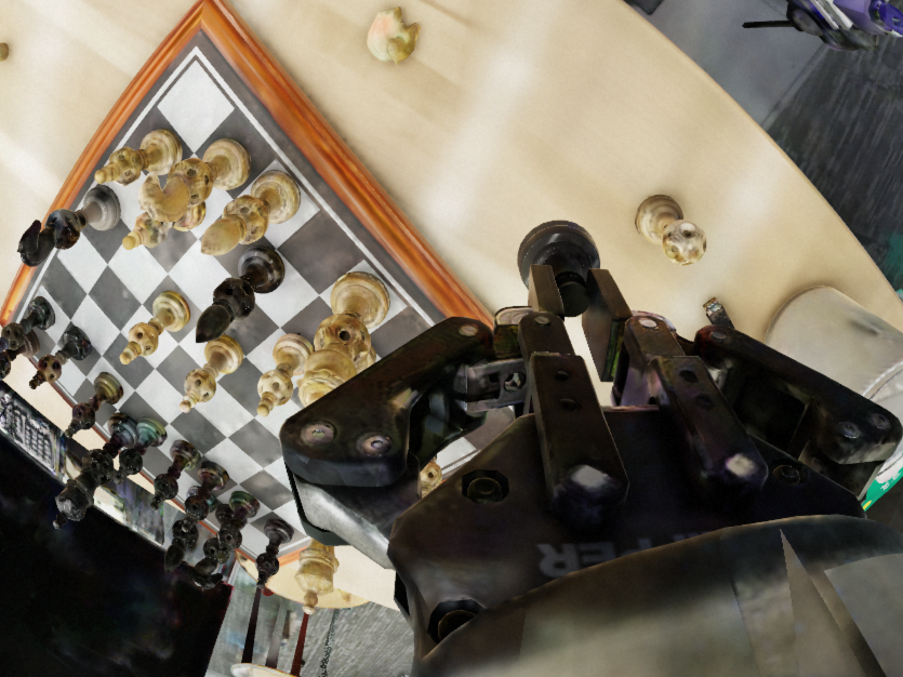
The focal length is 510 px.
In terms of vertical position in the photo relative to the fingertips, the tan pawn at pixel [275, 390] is further down.
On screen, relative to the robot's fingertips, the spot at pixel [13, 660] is lower.
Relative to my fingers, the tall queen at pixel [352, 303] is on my left.
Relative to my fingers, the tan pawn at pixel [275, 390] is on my left.
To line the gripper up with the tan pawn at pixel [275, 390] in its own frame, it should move 15.1 centimeters to the left and 9.6 centimeters down.
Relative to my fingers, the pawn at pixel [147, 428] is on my left.
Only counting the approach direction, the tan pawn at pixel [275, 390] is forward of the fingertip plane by 6.9 centimeters.
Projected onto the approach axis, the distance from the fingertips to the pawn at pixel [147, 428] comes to 10.6 centimeters.
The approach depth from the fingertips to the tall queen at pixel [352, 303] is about 9.9 centimeters.
